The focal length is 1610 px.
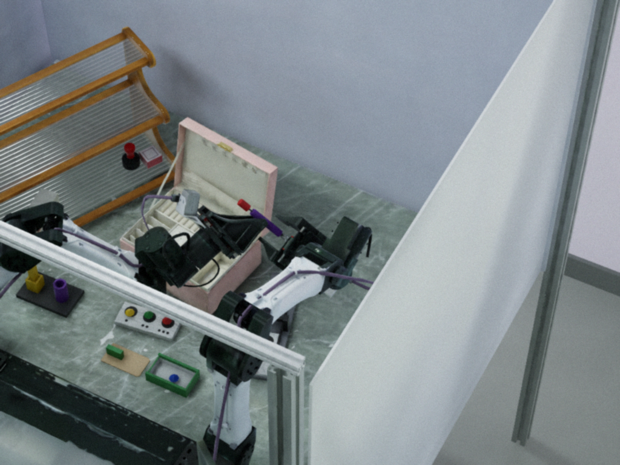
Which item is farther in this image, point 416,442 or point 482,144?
point 416,442

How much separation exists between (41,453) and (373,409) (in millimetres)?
846

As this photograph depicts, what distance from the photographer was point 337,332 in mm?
3196

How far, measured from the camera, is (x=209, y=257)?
2982 mm

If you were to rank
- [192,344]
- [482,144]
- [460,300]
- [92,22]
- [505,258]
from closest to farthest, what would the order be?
[482,144]
[460,300]
[505,258]
[192,344]
[92,22]

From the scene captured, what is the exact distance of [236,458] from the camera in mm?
2868

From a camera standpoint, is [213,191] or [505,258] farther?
[213,191]

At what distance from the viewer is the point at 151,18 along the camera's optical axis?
3.39 m

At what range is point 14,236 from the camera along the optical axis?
2.14 m

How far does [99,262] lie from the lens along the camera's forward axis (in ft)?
9.60

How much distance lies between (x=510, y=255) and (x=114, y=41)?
36.73 inches

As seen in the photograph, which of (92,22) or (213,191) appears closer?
(213,191)

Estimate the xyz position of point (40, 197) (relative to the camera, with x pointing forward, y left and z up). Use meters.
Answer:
(3.337, 0.559, 0.073)

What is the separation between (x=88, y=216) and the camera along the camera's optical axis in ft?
10.97

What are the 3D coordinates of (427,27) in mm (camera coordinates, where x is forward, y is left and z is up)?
(3006, -219, 383)

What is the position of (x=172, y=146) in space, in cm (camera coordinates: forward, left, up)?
(350.2, 30.0, 18.6)

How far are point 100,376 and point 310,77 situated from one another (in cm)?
73.5

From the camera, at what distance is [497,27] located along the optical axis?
2.92 meters

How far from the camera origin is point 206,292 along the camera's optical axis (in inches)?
124.32

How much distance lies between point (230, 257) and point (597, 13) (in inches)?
31.35

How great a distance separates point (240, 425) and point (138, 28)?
101.1 centimetres

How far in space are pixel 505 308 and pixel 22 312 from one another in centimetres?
96.4

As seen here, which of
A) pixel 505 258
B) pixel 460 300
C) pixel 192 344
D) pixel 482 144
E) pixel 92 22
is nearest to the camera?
pixel 482 144
